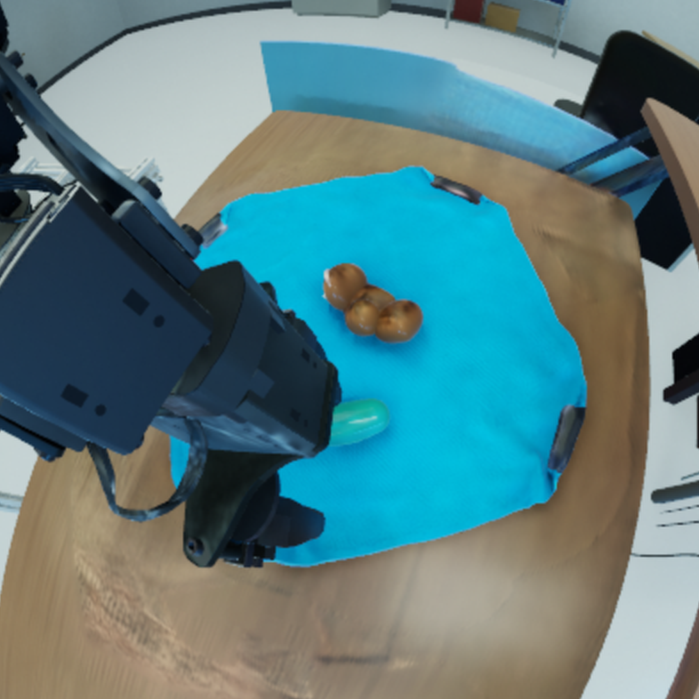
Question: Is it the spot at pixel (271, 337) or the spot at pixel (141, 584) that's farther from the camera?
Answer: The spot at pixel (141, 584)

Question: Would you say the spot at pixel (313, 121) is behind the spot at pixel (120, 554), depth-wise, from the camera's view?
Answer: Yep

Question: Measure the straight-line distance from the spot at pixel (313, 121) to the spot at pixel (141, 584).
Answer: Roughly 0.472 metres

